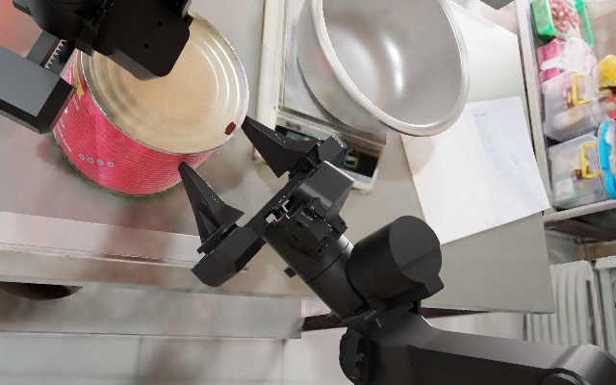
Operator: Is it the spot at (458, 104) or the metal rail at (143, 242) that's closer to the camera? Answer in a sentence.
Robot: Comparing how far the spot at (458, 104) and the metal rail at (143, 242) are from the camera, the nearer is the metal rail at (143, 242).
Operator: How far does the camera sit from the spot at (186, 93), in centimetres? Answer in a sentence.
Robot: By my estimate, the spot at (186, 93) is 50.4cm from the camera.
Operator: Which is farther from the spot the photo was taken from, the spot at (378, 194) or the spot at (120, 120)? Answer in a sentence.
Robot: Of the spot at (378, 194) and the spot at (120, 120), the one with the larger depth is the spot at (378, 194).
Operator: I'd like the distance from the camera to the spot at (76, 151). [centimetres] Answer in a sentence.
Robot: Measured from the camera, the spot at (76, 151) is 51.4cm away.
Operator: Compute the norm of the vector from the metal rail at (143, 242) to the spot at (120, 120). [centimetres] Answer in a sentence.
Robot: As the crow flies, the metal rail at (143, 242) to the spot at (120, 120) is 14.5cm.
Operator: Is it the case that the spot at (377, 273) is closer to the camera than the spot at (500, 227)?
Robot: Yes
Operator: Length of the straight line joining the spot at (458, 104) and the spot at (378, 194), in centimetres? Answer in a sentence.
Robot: Measured point to point, the spot at (458, 104) and the spot at (378, 194) are 17.5cm apart.
